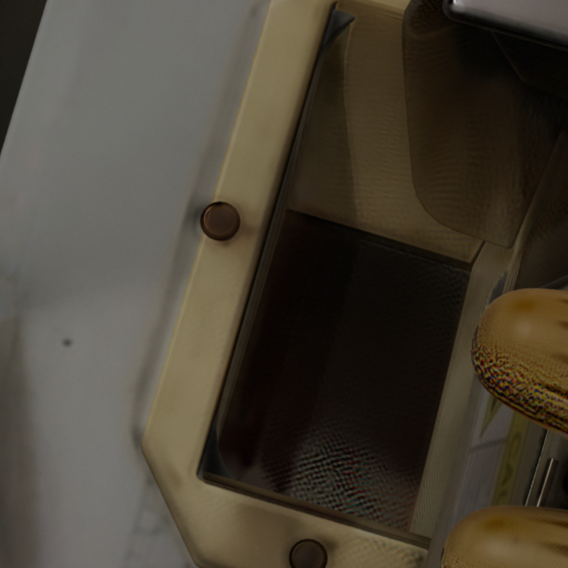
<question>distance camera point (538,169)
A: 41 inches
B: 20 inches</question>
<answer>B: 20 inches</answer>
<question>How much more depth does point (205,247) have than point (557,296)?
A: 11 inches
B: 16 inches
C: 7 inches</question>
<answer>C: 7 inches</answer>
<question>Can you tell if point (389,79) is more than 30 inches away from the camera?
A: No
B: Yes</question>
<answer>A: No</answer>
